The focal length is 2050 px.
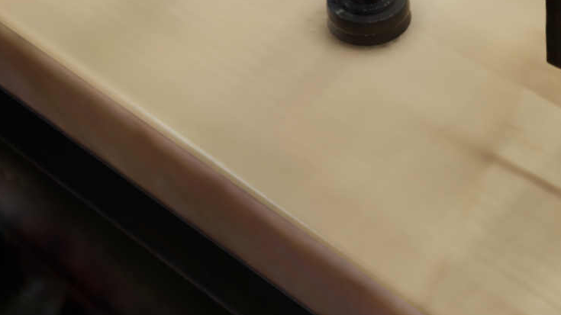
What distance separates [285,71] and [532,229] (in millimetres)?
116

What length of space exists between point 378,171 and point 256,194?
0.042m

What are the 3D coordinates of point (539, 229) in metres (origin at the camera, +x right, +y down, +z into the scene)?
(0.083, 0.023, 0.659)

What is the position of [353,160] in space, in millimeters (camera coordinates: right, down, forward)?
(25, 1, 689)

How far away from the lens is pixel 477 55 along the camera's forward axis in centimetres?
72.1

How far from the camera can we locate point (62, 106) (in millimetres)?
756

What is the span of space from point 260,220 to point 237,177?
0.017 metres

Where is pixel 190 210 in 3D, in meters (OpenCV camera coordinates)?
(-0.032, 0.019, 0.723)

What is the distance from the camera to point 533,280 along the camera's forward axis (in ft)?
2.110

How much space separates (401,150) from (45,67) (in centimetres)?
14.3

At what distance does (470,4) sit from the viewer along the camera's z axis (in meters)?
0.741

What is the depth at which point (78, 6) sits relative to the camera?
2.493ft

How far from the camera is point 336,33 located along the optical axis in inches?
28.80

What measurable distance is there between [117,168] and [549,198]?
0.170m

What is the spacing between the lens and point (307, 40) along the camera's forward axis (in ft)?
2.411

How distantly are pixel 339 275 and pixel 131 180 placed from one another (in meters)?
0.114

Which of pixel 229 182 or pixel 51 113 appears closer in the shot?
pixel 229 182

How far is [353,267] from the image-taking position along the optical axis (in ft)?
2.154

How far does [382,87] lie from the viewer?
2.341ft
